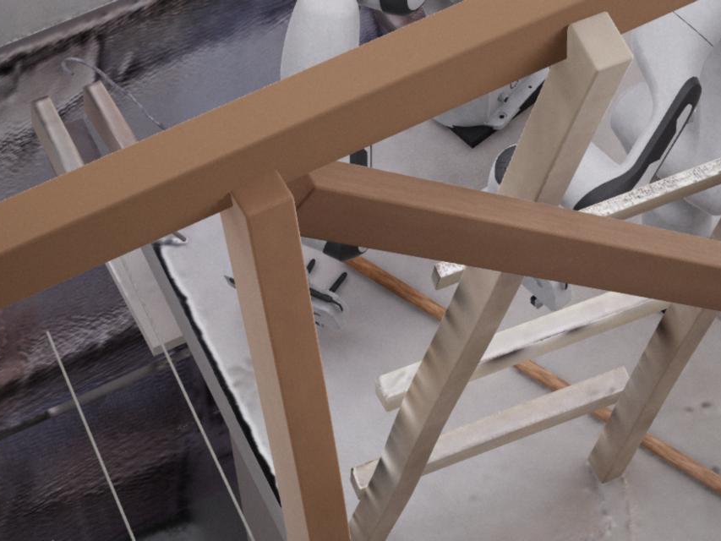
In this image, the depth of the brown wooden pole at pixel (658,447) is roughly 4.2 metres.
The spot at (460,115) sits 4.5 metres from the camera.
Looking through the camera, the spot at (702,40) is about 3.8 metres away.
The segment joining the brown wooden pole at pixel (658,447) and the spot at (320,52) has a length of 0.8 metres.
